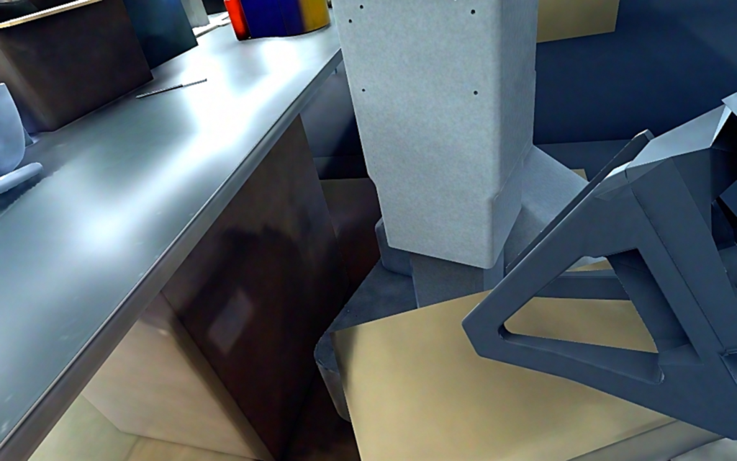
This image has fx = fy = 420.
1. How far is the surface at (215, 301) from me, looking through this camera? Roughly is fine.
71cm
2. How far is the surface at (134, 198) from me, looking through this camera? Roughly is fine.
34cm
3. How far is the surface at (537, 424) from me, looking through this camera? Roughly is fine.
43cm
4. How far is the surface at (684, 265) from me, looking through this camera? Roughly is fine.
9cm
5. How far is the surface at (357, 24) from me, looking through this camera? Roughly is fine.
46cm
